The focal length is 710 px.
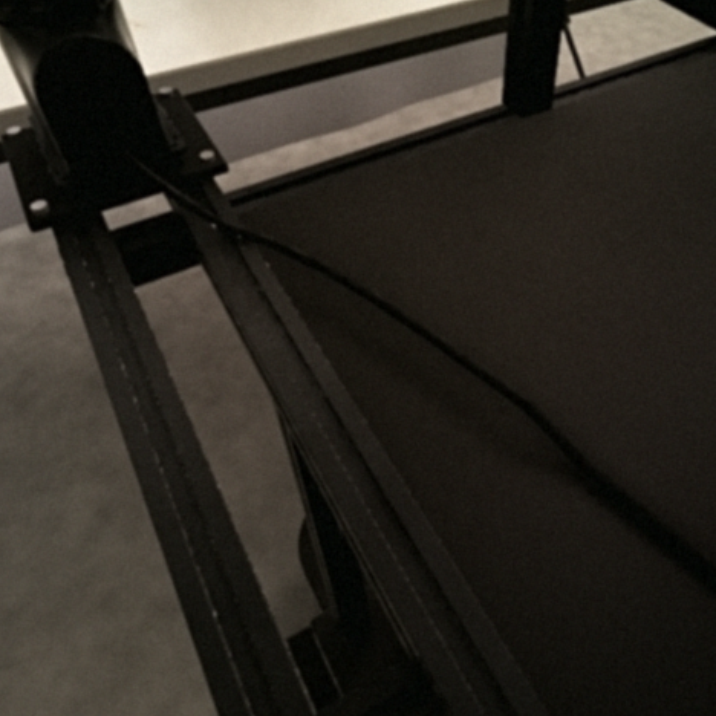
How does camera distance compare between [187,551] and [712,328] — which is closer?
[187,551]

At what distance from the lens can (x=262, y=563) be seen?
1116mm

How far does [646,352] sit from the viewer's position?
0.384 metres

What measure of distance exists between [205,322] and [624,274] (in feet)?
3.692

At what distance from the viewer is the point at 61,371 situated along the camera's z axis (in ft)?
4.589

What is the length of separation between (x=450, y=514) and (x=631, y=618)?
0.089m

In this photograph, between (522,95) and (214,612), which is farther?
(522,95)

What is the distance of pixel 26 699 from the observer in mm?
1029

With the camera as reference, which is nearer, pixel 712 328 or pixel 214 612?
pixel 214 612

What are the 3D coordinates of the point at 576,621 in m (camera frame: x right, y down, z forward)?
(0.092, 0.111, 0.297)

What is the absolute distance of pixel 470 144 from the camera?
523 mm

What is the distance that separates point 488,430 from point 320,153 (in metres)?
1.546

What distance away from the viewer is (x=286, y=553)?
44.19 inches

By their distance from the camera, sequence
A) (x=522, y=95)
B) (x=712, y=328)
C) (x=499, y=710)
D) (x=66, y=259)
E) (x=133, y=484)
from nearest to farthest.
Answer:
(x=499, y=710), (x=712, y=328), (x=66, y=259), (x=522, y=95), (x=133, y=484)

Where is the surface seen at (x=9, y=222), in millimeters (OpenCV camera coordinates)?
(-755, -301, 1646)

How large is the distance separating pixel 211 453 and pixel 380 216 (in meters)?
0.855

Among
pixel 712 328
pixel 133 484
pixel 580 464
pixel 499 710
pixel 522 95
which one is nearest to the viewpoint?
pixel 499 710

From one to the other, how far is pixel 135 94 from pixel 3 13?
7.3 centimetres

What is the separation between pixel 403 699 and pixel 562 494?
11.4 cm

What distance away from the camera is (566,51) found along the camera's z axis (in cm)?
205.8

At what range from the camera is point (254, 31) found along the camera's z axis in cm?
62.6

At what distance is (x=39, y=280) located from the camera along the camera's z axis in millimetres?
1566

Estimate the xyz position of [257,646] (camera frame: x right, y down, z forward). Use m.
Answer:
(-0.037, 0.108, 0.281)
